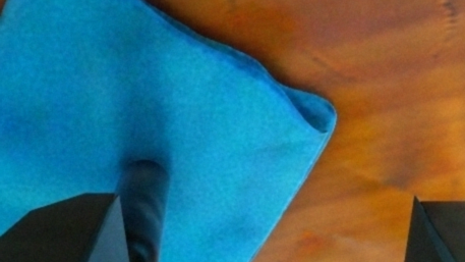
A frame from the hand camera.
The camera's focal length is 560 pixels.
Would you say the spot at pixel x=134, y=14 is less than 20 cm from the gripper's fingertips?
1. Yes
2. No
1
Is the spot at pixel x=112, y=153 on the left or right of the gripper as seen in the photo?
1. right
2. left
2
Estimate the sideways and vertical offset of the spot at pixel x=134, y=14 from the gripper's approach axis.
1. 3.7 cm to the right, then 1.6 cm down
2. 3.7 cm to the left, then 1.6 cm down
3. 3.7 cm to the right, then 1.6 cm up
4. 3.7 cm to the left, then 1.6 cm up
4
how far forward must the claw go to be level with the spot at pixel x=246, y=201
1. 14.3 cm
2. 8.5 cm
2
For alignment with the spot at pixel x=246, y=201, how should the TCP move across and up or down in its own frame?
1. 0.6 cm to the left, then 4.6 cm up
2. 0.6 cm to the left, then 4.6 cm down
2
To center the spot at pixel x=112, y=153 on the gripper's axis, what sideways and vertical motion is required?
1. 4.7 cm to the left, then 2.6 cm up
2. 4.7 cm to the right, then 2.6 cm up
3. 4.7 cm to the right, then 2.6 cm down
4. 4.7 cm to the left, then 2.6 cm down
4
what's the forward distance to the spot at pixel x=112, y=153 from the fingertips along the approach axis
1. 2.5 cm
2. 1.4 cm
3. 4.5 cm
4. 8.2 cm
4
